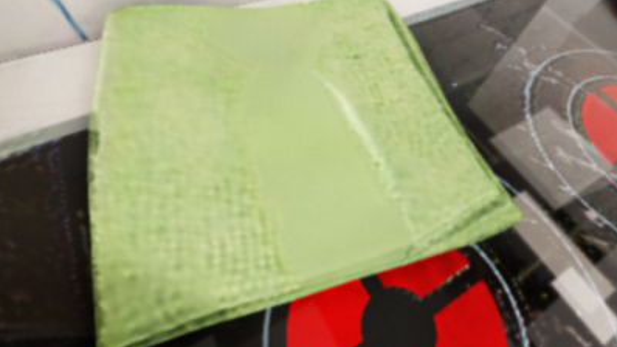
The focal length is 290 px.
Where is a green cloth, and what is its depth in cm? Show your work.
Position in the image: (375, 157)
Edges: (88, 193), (437, 81)
Size in pixels = √((437 - 88)² + (193 - 81)²) = 367 px
Real size ≈ 10.1 cm
Depth = focal length · real size / size in pixels = 290 · 10.1 / 367 = 8.0 cm
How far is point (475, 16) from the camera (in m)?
0.125
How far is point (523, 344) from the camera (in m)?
0.066
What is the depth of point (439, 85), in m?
0.103
